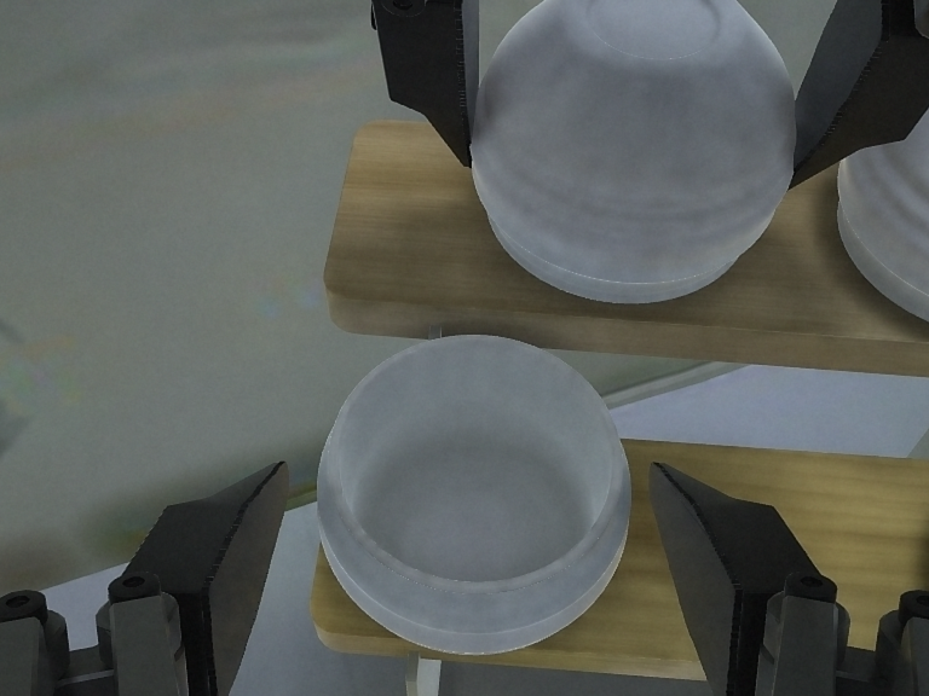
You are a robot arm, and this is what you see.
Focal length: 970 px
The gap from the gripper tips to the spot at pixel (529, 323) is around 3.2 cm.
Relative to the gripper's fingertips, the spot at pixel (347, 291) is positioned 2.5 cm left, 3.2 cm up and 1.7 cm forward.
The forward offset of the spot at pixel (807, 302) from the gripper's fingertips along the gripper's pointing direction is 1.5 cm.
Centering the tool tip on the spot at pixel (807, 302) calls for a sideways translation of 6.9 cm right.
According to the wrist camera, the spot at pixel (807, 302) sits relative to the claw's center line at 3.0 cm up.
